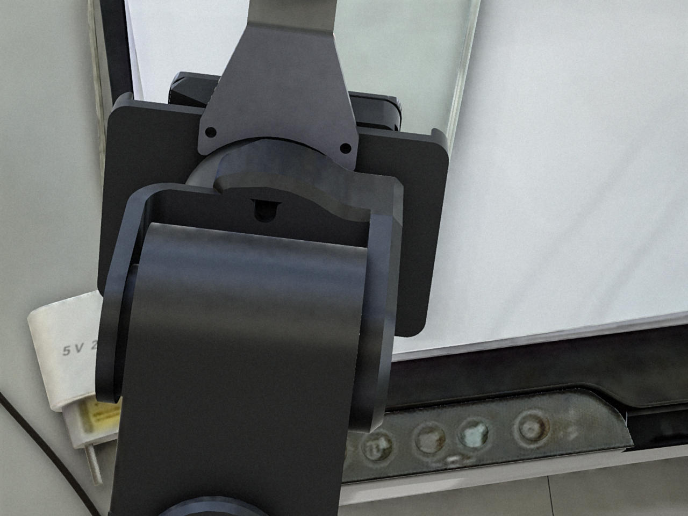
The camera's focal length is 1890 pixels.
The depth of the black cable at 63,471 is 87.7 cm.
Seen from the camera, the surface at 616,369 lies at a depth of 71.8 cm.
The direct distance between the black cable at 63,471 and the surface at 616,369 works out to 28.8 cm.
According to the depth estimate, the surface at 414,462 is 71.1 cm from the camera.
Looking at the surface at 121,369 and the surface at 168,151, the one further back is the surface at 168,151.
